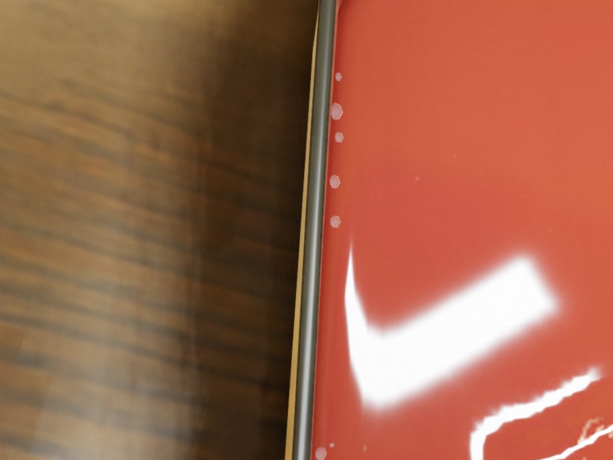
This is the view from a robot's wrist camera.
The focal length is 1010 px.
Range to the point at 314,99?
Answer: 9.5 cm
How far does the point at 314,99 sit from the point at 129,366?
Answer: 5.5 cm
How far back from the lens is the point at 259,3?
Answer: 14.1 cm
Estimate, in the real 3D scene, the distance from the point at 259,3 to the point at 229,341.
Answer: 4.7 cm
What's the spatial distance between the point at 215,452 and the point at 280,169?
Answer: 3.9 cm
Distance of the point at 209,299 from the lens?
Answer: 13.6 cm
The point at 129,366 is how far from the camera?
Answer: 13.3 cm
